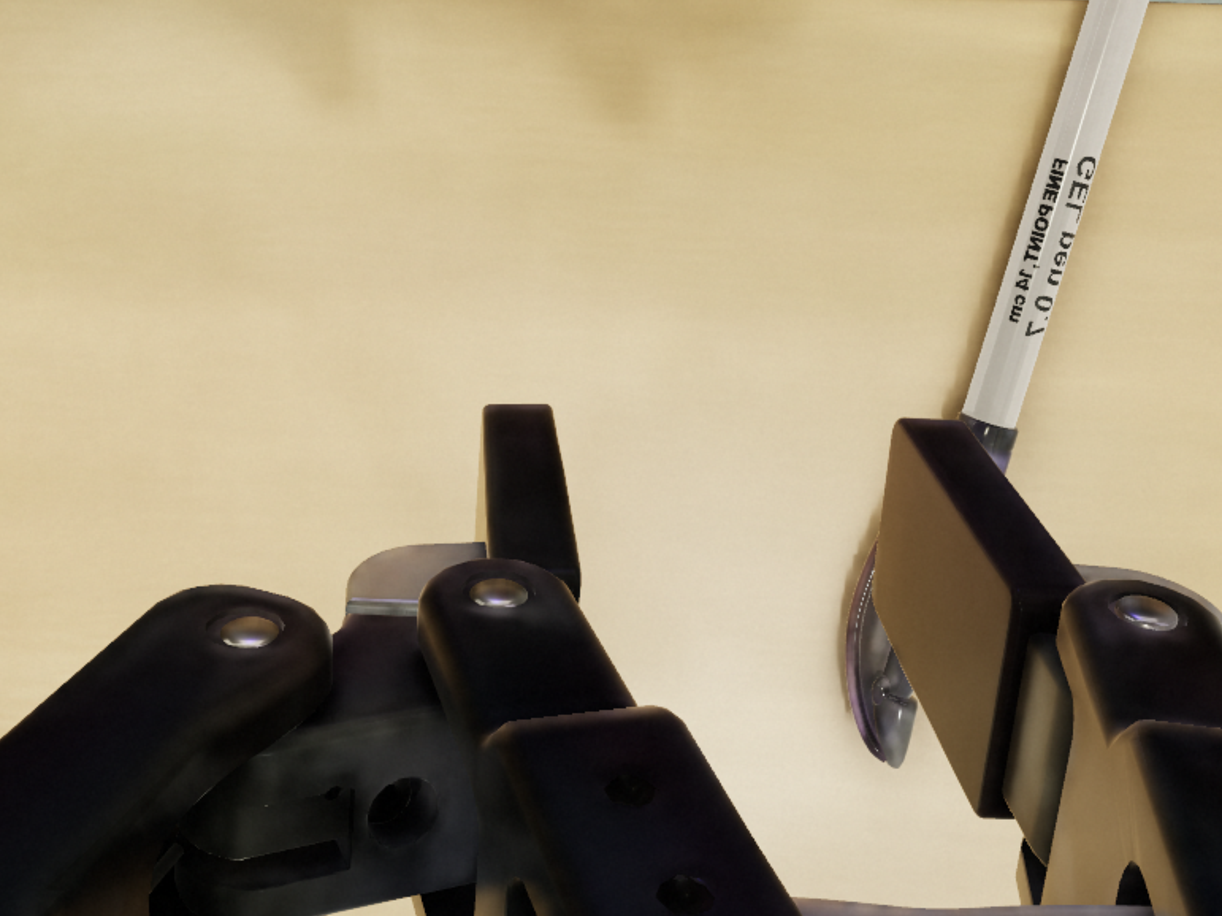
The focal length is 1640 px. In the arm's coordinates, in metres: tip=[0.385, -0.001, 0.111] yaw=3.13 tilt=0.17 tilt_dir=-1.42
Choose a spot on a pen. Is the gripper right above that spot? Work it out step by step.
Pen: pixel (1057, 219)
Where the gripper would land: (625, 326)
Offset right in the picture ≈ 0.065 m
Offset up in the picture ≈ 0.021 m
Picture right, in the arm's axes = (cos(yaw), sin(yaw)) = (cos(3.13), sin(3.13)) = (-1.000, 0.012)
Picture up, in the arm's axes = (-sin(yaw), cos(yaw)) = (-0.012, -1.000)
Move = offset right × picture right + offset up × picture up = 0.065 × (-1.000, 0.012) + 0.021 × (-0.012, -1.000) = (-0.065, -0.020) m
Target = tip + move = (0.385, -0.001) + (-0.065, -0.020) = (0.320, -0.021) m
Length of the move = √((-0.065)² + (-0.020)²) = 0.068 m
Lined up (within 0.02 m)? 0.068 ≥ 0.02, so no
